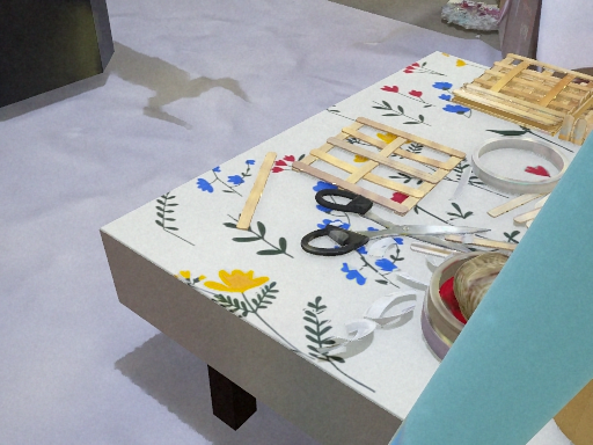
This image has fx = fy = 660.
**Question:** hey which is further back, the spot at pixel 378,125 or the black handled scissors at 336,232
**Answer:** The spot at pixel 378,125

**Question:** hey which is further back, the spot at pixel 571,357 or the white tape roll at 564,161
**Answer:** The white tape roll at 564,161

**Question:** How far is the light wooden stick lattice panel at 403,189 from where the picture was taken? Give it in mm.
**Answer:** Approximately 544 mm

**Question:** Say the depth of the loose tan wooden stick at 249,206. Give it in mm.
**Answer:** Approximately 523 mm

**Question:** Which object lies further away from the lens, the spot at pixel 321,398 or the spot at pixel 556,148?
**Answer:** The spot at pixel 556,148

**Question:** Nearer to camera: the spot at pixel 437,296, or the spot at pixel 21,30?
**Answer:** The spot at pixel 437,296

